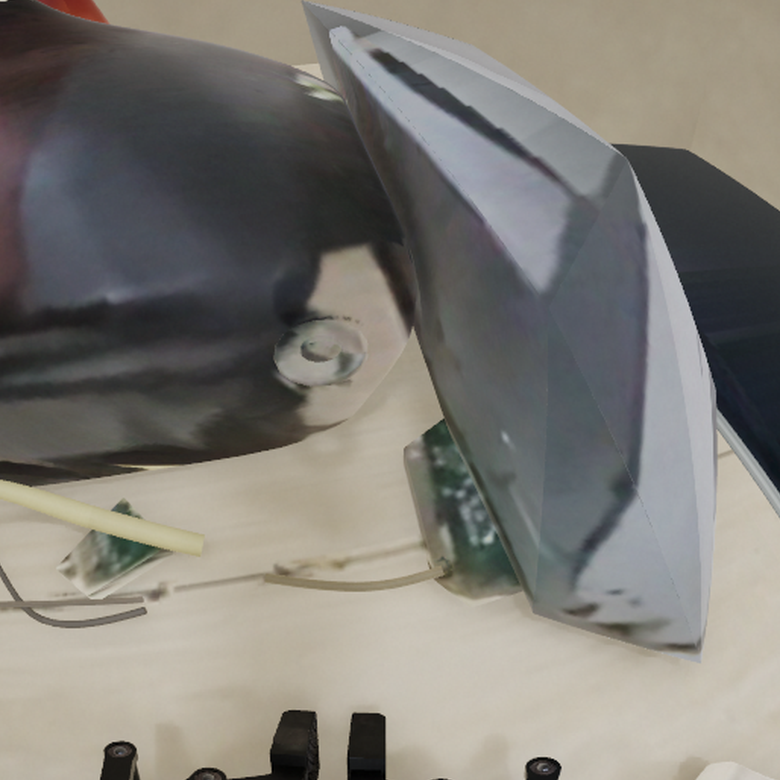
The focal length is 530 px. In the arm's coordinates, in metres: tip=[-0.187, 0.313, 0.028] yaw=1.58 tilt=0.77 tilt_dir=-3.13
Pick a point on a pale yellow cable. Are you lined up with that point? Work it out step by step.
Pale yellow cable: pixel (73, 509)
Going straight down, the gripper lands at: (338, 744)
Error right in the picture ≈ -0.079 m
Error up in the picture ≈ 0.055 m
Picture right, in the arm's axes = (cos(yaw), sin(yaw)) = (cos(1.58), sin(1.58)) = (-0.009, 1.000)
Picture up, in the arm's axes = (-sin(yaw), cos(yaw)) = (-1.000, -0.009)
Move = error right × picture right + error up × picture up = -0.079 × (-0.009, 1.000) + 0.055 × (-1.000, -0.009) = (-0.054, -0.079) m
New position = tip + move = (-0.187, 0.313) + (-0.054, -0.079) = (-0.241, 0.234) m
Distance to move = √((-0.054)² + (-0.079)²) = 0.096 m
Lined up (within 0.02 m)? 0.096 ≥ 0.02, so no
